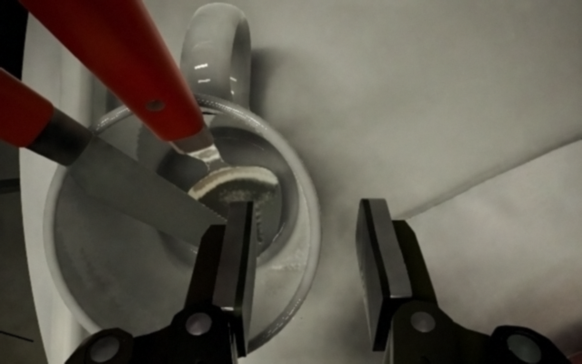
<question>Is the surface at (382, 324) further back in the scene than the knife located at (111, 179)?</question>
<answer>No.</answer>
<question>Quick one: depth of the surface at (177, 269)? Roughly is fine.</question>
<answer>Depth: 0.20m.</answer>
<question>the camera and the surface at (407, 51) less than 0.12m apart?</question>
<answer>No.</answer>
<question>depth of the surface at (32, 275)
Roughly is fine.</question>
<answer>0.23m.</answer>
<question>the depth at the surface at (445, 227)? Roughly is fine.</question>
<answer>Roughly 0.22m.</answer>
